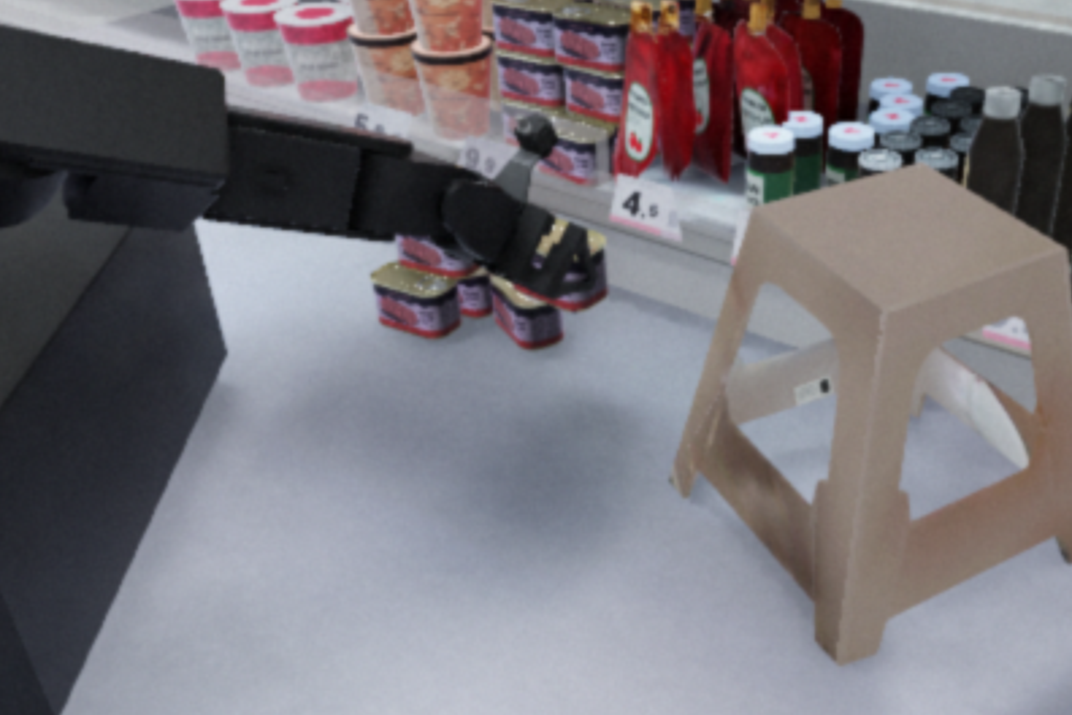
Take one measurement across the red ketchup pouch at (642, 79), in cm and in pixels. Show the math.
True size ≈ 18.3 cm
Edges: (631, 175), (652, 5)
Apparent size = √((652 - 631)² + (175 - 5)²) = 171 px
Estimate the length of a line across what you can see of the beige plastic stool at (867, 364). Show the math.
True size ≈ 34.0 cm
Edges: (849, 181), (894, 617)
Apparent size = √((894 - 849)² + (617 - 181)²) = 438 px
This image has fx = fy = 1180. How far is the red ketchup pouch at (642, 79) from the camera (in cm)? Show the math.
Depth = focal length · true size / apparent size = 1180 · 18.3 / 171 = 126.3 cm
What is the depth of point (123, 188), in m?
0.746
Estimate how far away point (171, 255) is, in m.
1.061
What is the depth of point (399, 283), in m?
1.299
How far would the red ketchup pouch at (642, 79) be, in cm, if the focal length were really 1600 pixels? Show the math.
Depth = focal length · true size / apparent size = 1600 · 18.3 / 171 = 171.2 cm
